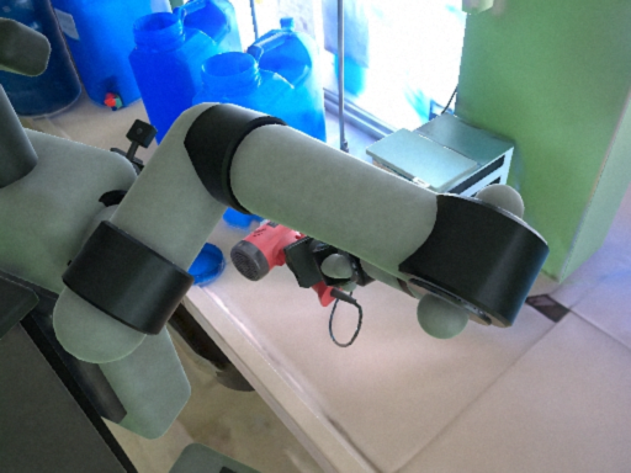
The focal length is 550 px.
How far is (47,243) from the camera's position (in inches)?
18.87

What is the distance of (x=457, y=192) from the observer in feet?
3.41

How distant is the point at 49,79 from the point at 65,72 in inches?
2.60

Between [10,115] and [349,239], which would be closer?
[349,239]

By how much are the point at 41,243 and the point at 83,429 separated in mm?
265

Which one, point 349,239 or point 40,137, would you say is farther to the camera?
point 40,137

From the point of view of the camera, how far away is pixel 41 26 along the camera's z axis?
1653 mm

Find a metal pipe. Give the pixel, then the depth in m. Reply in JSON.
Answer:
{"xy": [340, 32], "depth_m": 1.182}

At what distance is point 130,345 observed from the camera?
46.4 centimetres

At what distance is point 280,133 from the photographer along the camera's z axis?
438 millimetres

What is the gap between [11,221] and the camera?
483 millimetres

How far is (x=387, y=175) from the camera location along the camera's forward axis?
15.74 inches

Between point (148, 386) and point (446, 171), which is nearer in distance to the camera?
point (148, 386)

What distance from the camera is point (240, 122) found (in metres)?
0.45

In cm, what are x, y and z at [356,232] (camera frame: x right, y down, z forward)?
(2.9, -0.3, 38.9)

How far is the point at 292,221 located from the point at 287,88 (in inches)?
31.57

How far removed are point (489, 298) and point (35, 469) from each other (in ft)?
1.67

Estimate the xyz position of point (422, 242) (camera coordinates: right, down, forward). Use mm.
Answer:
(71, 4, 368)
